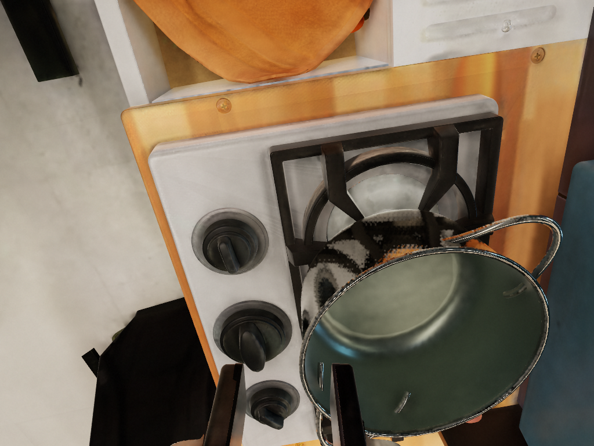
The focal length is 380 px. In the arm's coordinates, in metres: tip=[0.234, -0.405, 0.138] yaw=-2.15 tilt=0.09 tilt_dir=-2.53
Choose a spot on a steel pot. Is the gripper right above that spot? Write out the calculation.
Steel pot: at (438, 299)
Where the gripper would land: (276, 219)
Error right in the image ≈ 0.109 m
Error up in the image ≈ -0.055 m
Image right, in the arm's axes = (cos(yaw), sin(yaw)) = (cos(-2.15), sin(-2.15)) = (-0.547, -0.837)
Image up, in the arm's axes = (-sin(yaw), cos(yaw)) = (0.837, -0.547)
Move = error right * image right + error up * image up = 0.109 * (-0.547, -0.837) + (-0.055) * (0.837, -0.547) = (-0.106, -0.061) m
New position = tip + move = (0.234, -0.405) + (-0.106, -0.061) = (0.128, -0.466) m
Length of the move = sqrt((-0.106)^2 + (-0.061)^2) = 0.122 m
Lined up (within 0.02 m)? 0.122 >= 0.02, so no
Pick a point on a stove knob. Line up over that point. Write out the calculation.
Stove knob: at (265, 342)
Where the gripper would land: (276, 219)
Error right in the image ≈ -0.011 m
Error up in the image ≈ -0.094 m
Image right, in the arm's axes = (cos(yaw), sin(yaw)) = (cos(-2.15), sin(-2.15)) = (-0.547, -0.837)
Image up, in the arm's axes = (-sin(yaw), cos(yaw)) = (0.837, -0.547)
Move = error right * image right + error up * image up = -0.011 * (-0.547, -0.837) + (-0.094) * (0.837, -0.547) = (-0.073, 0.061) m
New position = tip + move = (0.234, -0.405) + (-0.073, 0.061) = (0.161, -0.344) m
Length of the move = sqrt((-0.073)^2 + 0.061^2) = 0.095 m
Lined up already (within 0.02 m)? 0.095 >= 0.02, so no
